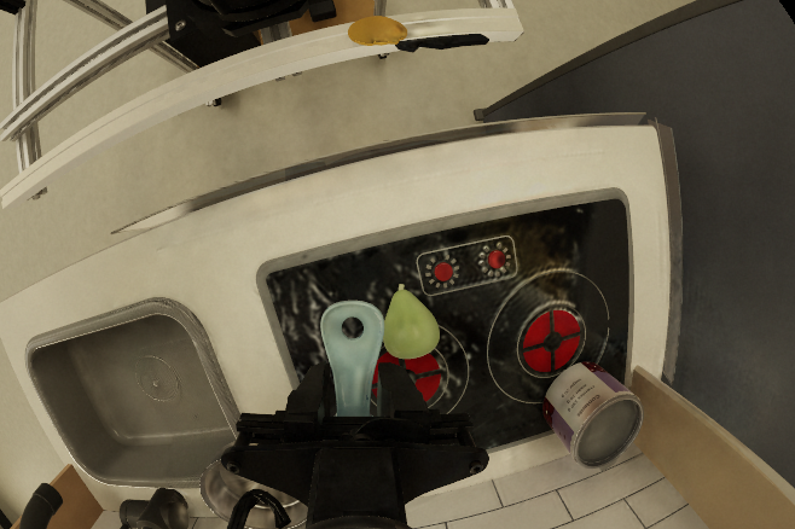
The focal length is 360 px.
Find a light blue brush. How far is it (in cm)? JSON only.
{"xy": [352, 387], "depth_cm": 17.9}
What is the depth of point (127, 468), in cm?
30.8
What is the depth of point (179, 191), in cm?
86.7
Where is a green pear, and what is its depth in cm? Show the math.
Location: (418, 337)
Edges: (387, 310), (429, 352)
Span in pixels = √((429 - 387)² + (352 - 310)²) = 59 px
Physical span ≈ 3.5 cm
Depth = focal length · physical span / span in pixels = 360 · 3.5 / 59 = 21.4 cm
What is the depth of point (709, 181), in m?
0.245
